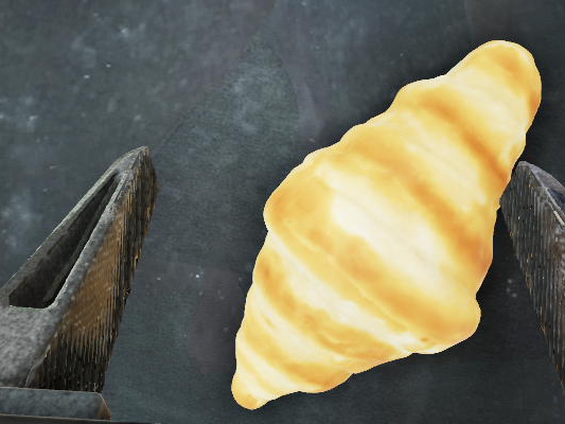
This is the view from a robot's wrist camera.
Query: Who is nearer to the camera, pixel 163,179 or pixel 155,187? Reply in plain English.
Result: That's pixel 155,187.
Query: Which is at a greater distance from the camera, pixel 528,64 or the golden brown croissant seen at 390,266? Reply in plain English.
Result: Pixel 528,64 is deeper.
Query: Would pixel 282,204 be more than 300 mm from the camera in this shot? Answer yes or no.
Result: no
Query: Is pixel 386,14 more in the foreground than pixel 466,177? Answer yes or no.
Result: no
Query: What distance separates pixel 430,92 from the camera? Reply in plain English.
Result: Close to 153 mm.
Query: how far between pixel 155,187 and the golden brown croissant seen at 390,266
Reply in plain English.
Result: I'd say 68 mm.
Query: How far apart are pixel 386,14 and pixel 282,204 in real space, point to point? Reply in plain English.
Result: roughly 80 mm
